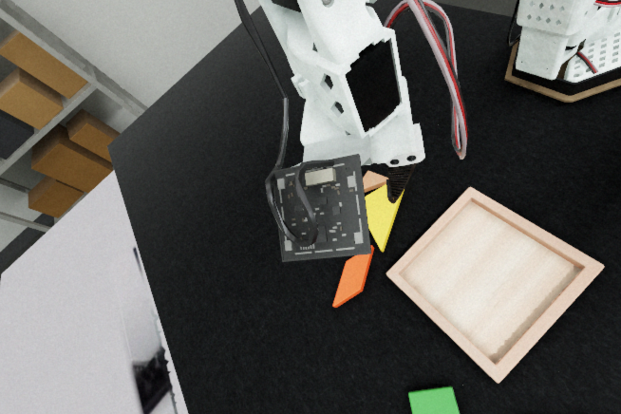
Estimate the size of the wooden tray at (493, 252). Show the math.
Real span ~ 12.1 cm
Edge pixels: (441, 329), (536, 225)
Span in pixels = sqrt((536 - 441)**2 + (329 - 225)**2) = 141 px
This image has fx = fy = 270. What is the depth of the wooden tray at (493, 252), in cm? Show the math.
Depth = focal length * real span / span in pixels = 270 * 12.1 / 141 = 23.2 cm
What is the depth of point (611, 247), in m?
0.223
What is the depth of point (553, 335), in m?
0.213
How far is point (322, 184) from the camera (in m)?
0.109
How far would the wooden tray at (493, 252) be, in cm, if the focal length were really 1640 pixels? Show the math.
Depth = focal length * real span / span in pixels = 1640 * 12.1 / 141 = 140.7 cm
